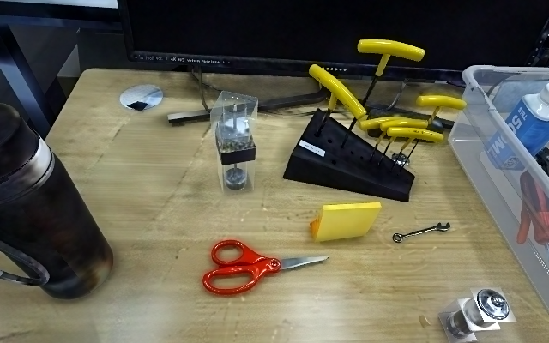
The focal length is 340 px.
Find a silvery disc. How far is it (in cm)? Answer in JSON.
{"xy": [136, 100], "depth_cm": 64.1}
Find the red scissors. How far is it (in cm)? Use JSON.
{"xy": [255, 261], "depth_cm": 44.1}
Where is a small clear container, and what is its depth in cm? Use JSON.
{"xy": [476, 314], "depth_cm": 35.7}
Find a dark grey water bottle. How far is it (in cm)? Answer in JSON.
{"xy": [81, 255], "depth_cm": 36.1}
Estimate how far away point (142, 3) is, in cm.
54.7
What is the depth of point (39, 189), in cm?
28.3
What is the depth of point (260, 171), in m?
0.556
